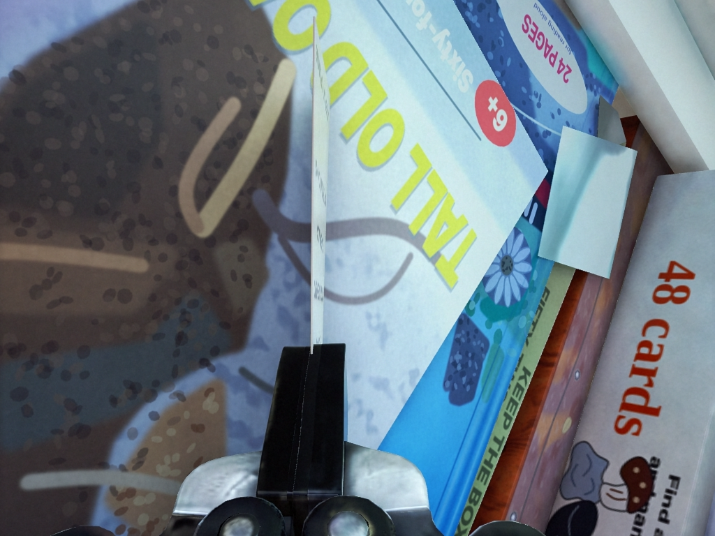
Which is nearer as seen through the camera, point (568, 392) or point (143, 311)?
point (143, 311)

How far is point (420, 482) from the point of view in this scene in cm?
9.1

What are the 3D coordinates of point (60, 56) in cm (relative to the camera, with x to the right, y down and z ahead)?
(-6.0, -4.3, 12.4)

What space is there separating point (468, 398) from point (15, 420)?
0.136m

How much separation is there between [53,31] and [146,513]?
0.337ft

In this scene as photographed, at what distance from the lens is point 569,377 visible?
0.251 m

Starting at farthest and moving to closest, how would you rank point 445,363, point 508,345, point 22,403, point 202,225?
1. point 508,345
2. point 445,363
3. point 202,225
4. point 22,403

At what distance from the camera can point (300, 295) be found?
161 millimetres

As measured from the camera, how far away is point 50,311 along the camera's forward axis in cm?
12.3

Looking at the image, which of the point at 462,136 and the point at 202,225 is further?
the point at 462,136

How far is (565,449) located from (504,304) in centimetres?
7.4

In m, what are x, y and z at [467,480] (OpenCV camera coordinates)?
(0.037, 0.071, 0.207)

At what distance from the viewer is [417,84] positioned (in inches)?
7.37

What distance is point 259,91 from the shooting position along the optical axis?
0.153 meters

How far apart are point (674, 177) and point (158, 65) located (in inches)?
9.62

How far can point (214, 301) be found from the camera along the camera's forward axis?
5.72 inches

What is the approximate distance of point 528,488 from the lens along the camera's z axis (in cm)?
23.4

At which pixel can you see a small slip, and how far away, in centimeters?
[605,127], 25.9 centimeters
